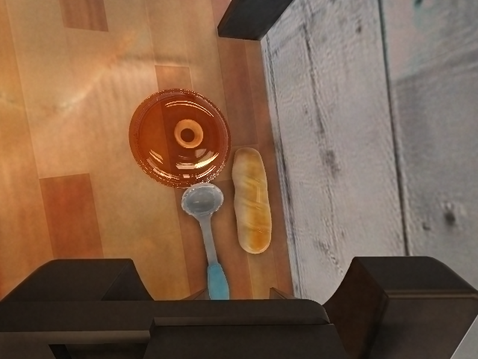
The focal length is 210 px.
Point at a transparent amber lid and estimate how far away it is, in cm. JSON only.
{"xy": [191, 152], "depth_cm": 17.8}
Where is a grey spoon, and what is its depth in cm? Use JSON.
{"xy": [200, 206], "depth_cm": 19.3}
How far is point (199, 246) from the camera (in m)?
0.195
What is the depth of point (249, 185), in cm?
18.9
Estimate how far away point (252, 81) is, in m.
0.218
